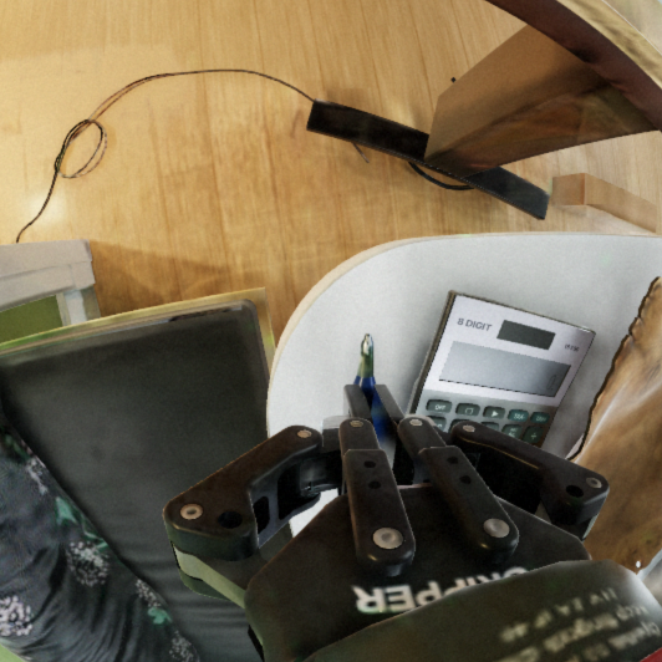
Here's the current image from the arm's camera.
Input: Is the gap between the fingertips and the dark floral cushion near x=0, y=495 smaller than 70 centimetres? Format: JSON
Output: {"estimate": true}
